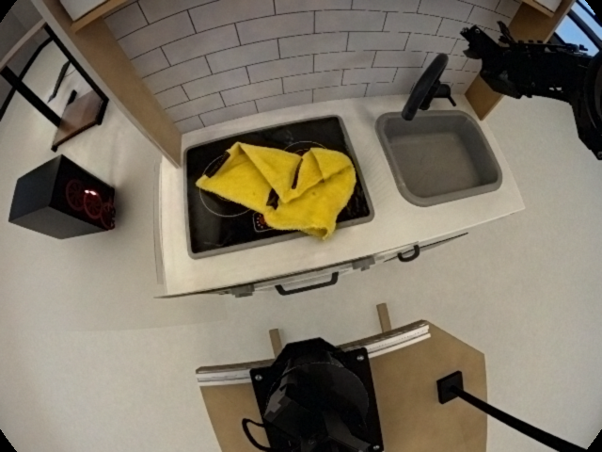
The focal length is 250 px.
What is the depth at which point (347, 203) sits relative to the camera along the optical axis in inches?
13.96

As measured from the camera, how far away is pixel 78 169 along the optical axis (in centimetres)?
70.2

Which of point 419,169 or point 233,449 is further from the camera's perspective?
point 419,169

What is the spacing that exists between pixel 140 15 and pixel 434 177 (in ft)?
1.749

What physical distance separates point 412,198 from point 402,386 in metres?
0.287

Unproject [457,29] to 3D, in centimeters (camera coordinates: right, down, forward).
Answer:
(25.0, -31.3, 25.5)

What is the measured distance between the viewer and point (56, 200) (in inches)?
23.08

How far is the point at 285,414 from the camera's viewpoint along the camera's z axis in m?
0.156

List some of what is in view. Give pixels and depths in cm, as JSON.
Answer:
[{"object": "yellow cloth", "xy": [247, 184], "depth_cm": 35.0}]

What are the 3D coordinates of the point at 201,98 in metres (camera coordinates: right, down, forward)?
(-0.155, -0.199, 0.335)

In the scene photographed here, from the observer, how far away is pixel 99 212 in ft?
2.732

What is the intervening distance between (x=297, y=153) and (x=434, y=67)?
9.35 inches

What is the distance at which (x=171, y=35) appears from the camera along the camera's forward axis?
0.213m

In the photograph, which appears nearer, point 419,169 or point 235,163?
point 235,163

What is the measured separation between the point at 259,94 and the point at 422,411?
1.872 feet

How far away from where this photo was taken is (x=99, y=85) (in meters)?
0.177

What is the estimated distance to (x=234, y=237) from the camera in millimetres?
345

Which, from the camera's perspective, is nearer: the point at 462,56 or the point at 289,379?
the point at 289,379
